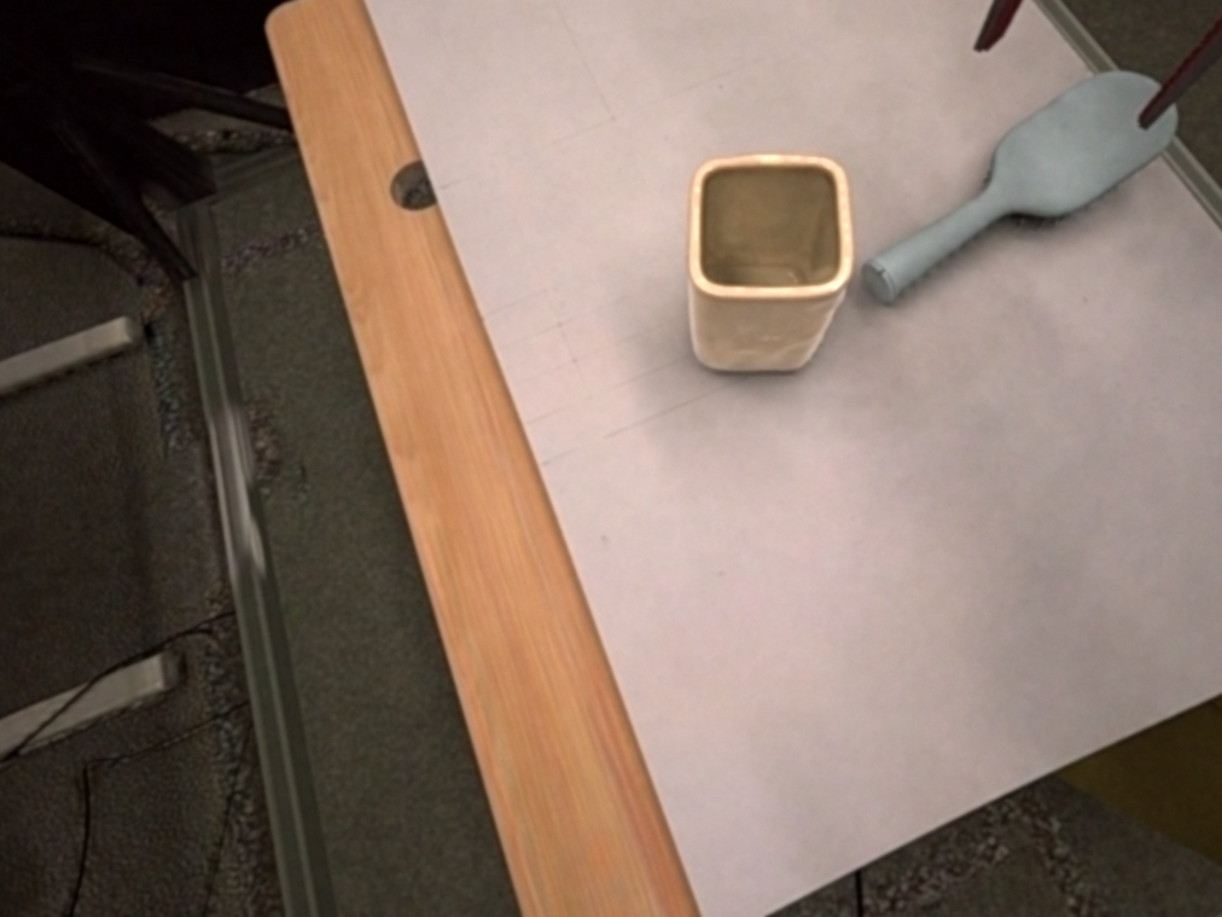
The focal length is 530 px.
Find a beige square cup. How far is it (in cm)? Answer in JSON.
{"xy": [784, 294], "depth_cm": 25.1}
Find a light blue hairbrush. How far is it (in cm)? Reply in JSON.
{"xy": [1081, 169], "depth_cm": 33.3}
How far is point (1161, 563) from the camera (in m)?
0.312
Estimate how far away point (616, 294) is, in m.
0.376
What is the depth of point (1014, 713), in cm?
29.7
